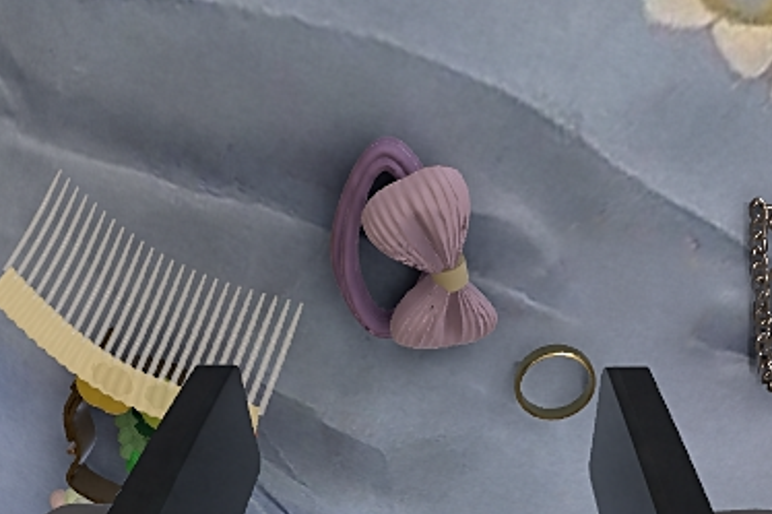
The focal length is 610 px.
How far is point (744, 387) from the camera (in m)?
0.174
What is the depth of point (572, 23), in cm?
12.7
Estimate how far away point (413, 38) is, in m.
0.127
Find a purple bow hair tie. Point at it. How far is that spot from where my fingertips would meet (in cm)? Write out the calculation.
Where the fingertips would meet: at (421, 405), depth ≈ 9.6 cm
Purple bow hair tie: at (417, 236), depth ≈ 12.9 cm
Ahead = object depth - fingertip depth = 12.9 - 9.6 = 3.3 cm
Right of the fingertips ≈ -0.3 cm
Down from the fingertips ≈ -3.0 cm
Straight-line distance = sqrt(ahead^2 + right^2 + down^2) = sqrt(3.3^2 + (-0.3)^2 + (-3.0)^2) = 4.5 cm
